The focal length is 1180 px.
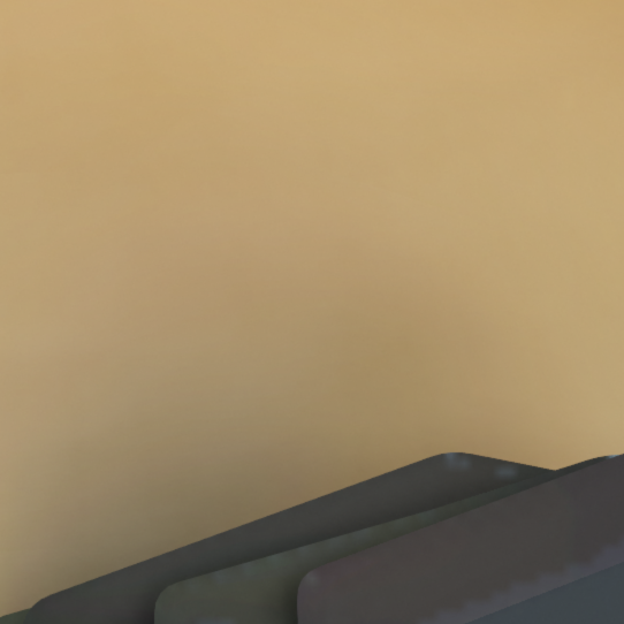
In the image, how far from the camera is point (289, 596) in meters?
0.237

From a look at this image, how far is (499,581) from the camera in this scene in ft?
0.754

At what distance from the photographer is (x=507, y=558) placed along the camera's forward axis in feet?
0.765

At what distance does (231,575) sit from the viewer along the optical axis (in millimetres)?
241

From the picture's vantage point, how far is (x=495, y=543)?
236mm

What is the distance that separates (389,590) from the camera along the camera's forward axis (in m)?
0.229

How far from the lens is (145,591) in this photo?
0.811ft

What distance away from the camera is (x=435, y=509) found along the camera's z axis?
256 mm

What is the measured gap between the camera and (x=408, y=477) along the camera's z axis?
0.270 meters
